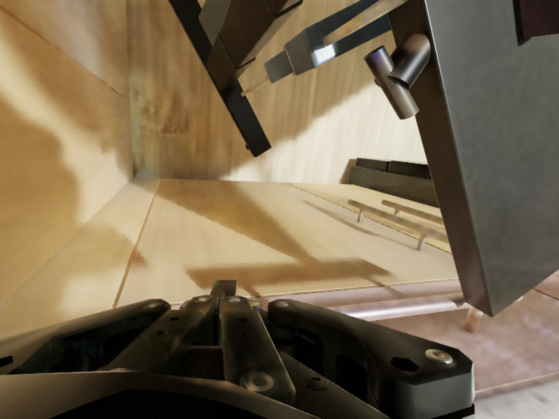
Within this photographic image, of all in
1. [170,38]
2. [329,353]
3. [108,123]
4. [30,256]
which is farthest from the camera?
[170,38]

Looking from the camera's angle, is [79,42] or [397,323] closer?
[397,323]

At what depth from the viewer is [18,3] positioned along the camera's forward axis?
0.181 m

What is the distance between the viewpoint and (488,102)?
136 mm

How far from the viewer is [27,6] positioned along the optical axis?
0.193 m

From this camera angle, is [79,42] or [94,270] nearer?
[94,270]

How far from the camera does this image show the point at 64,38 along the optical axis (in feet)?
0.867

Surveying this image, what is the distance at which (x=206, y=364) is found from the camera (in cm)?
5.9

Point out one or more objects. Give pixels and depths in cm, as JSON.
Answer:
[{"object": "light wooden panel", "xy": [295, 250], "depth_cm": 34.0}]

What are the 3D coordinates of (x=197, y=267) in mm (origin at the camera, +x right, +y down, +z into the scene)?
(-91, 62, 261)

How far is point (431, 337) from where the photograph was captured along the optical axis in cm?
21.3

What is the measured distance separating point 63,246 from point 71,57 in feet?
0.781

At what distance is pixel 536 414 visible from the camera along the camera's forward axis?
0.120 meters

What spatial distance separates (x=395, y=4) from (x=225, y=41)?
20.15 inches

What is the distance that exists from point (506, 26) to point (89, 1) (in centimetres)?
50.4

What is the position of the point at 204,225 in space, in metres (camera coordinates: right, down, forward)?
(-0.125, 0.025, 0.389)

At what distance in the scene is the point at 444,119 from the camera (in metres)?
0.132

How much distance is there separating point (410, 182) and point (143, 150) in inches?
34.21
